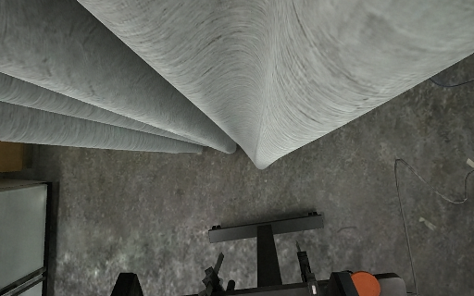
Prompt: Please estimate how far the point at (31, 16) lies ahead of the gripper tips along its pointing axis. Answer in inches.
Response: 4.1 in.

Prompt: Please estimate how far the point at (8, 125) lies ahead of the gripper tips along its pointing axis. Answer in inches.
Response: 8.2 in.

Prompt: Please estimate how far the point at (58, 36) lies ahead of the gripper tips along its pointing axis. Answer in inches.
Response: 4.8 in.

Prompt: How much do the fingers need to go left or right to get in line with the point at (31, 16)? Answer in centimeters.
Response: 13.8 cm to the left.

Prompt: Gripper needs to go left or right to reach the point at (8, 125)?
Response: Left.

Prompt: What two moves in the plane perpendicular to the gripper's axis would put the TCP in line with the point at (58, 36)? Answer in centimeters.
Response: 13.6 cm to the left, 9.7 cm up.

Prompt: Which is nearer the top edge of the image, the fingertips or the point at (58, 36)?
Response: The point at (58, 36).

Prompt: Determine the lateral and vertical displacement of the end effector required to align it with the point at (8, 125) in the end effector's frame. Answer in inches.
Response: 11.7 in to the left, 0.5 in down.

